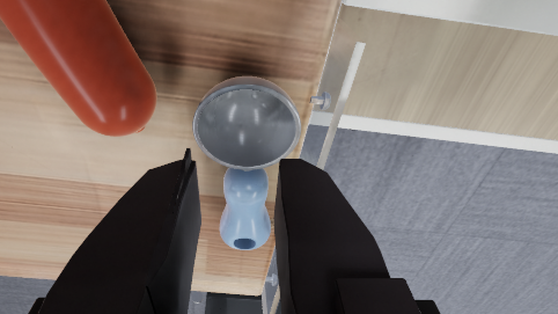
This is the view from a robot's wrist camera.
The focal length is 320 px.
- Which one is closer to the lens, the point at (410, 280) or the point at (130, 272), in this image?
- The point at (130, 272)
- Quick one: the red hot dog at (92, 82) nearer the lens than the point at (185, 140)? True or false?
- True
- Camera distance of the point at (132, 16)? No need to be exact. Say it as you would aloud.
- Ten centimetres
